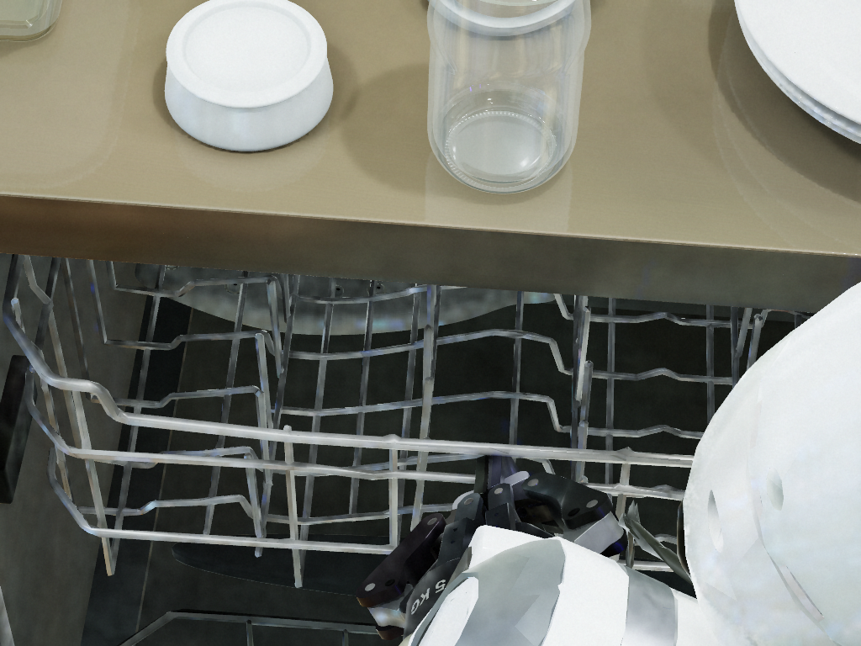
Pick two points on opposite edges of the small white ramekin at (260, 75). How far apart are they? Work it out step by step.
Physical span ≈ 7.0 cm
Endpoints: (166, 75), (331, 75)
Span in pixels = 331 − 166 = 165 px
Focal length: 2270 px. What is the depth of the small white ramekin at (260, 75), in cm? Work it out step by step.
Distance from the camera = focal length × physical span ÷ span in pixels = 2270 × 7.0 ÷ 165 = 96.3 cm
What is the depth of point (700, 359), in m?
1.884
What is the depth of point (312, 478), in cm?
126.5
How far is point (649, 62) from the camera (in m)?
1.008
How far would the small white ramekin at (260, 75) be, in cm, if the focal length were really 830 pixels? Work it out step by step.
Distance from the camera = focal length × physical span ÷ span in pixels = 830 × 7.0 ÷ 165 = 35.2 cm
